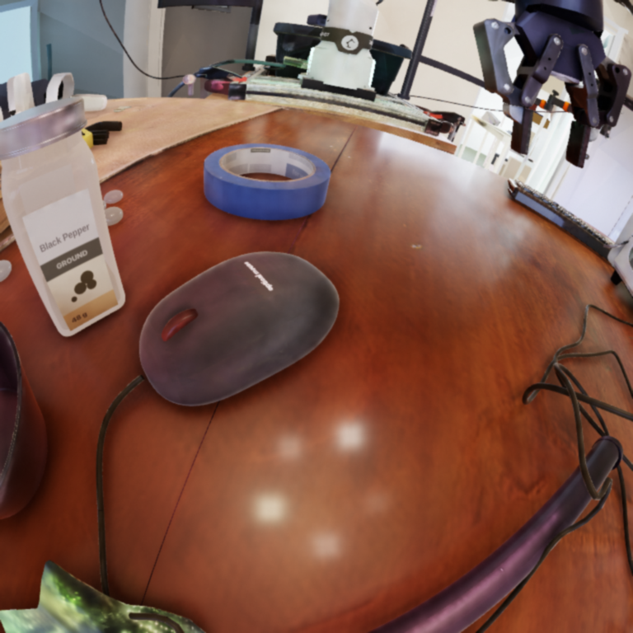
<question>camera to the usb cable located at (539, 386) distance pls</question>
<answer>It's 124 mm away.</answer>
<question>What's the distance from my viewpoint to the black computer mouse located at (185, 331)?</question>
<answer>The depth is 118 mm.</answer>
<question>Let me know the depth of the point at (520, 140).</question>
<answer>Maybe 181 mm.</answer>
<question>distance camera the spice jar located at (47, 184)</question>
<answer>Estimated at 82 mm.</answer>
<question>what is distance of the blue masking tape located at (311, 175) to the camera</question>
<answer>Roughly 235 mm.</answer>
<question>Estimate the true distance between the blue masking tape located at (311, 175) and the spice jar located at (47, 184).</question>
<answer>approx 192 mm</answer>
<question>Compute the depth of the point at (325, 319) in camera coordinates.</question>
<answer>It's roughly 148 mm from the lens.</answer>
